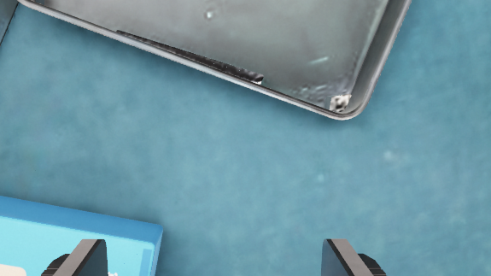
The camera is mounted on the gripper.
up/down in my cam frame to face the spot at [350, 25]
=> Up, in the camera frame.
After a 10 centimetres push forward along its pointing axis, is the end effector still shy of the spot at [350, 25]? Reply YES or NO.
=> YES
Is the spot at [350, 25] left or right of the gripper, and by how much?
=> Around 10.9 centimetres to the right.
